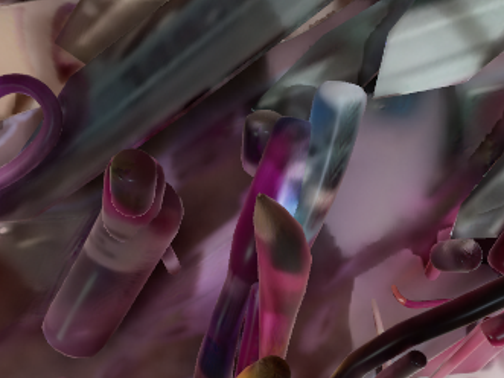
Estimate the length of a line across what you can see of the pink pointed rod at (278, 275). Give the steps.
True size ≈ 1.1 cm
Edges: (259, 277), (308, 274)
Apparent size = √((308 − 259)² + (277 − 274)²) = 49 px
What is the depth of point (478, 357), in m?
0.230
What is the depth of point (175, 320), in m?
0.178
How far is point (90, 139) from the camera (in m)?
0.164
